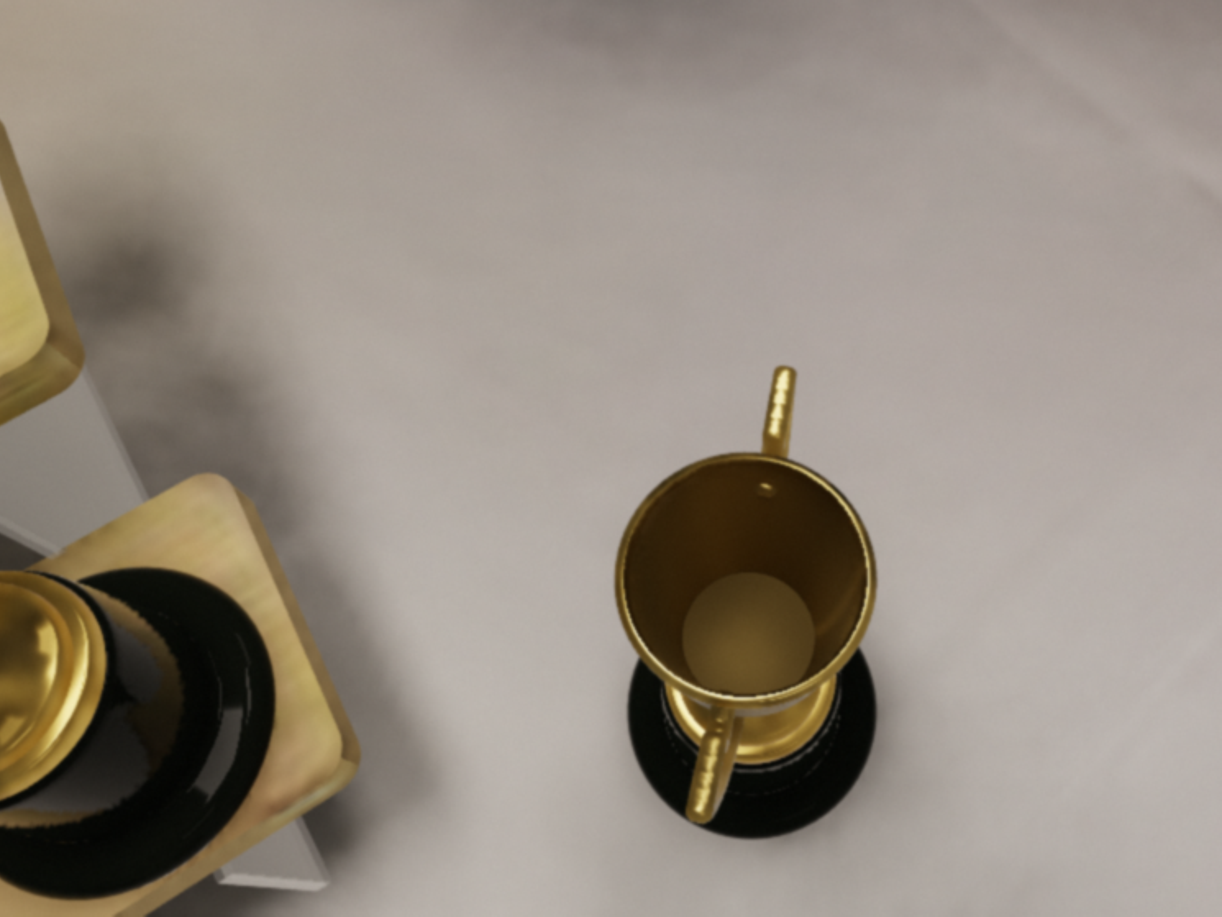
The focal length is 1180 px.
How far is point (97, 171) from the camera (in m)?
0.285
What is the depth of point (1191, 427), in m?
0.251
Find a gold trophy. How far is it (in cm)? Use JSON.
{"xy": [763, 593], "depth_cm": 18.0}
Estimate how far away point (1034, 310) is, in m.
0.264
